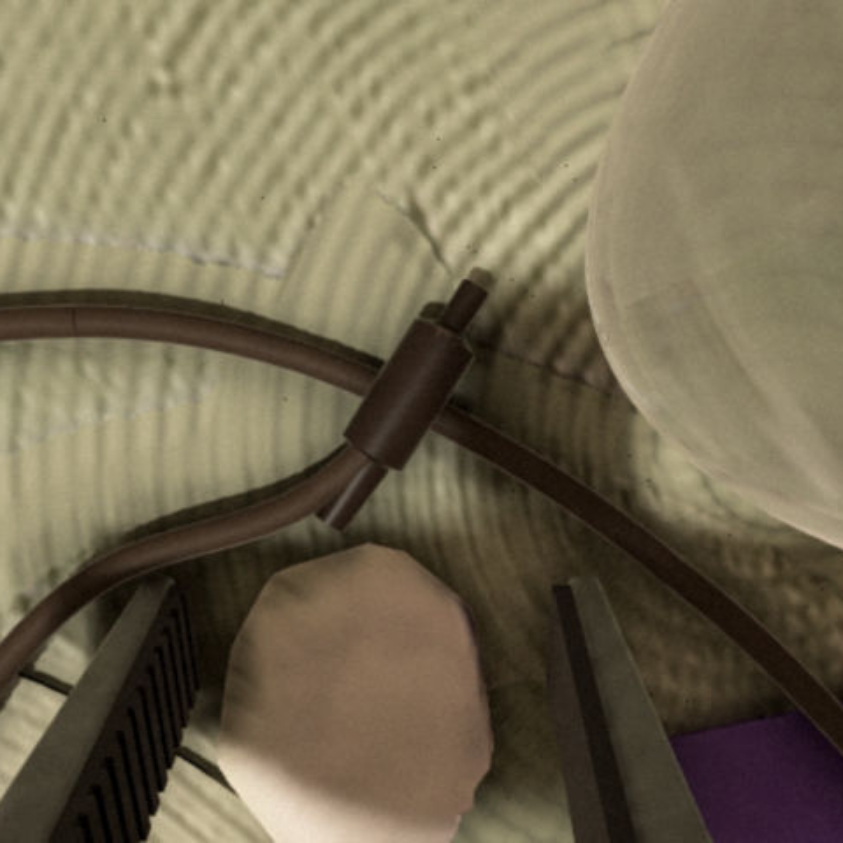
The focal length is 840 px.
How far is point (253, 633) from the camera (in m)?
0.14
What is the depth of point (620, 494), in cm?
14.7
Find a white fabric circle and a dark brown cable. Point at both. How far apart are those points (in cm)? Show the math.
White fabric circle: at (389, 691), depth ≈ 14.1 cm
Dark brown cable: at (404, 378), depth ≈ 13.3 cm
Gap in the image plane ≈ 5.2 cm
Depth gap = 14.1 − 13.3 = 0.8 cm
Distance = √(gap in the image plane² + depth gap²) = √(5.2² + 0.8²) = 5.3 cm
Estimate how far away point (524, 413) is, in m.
0.15
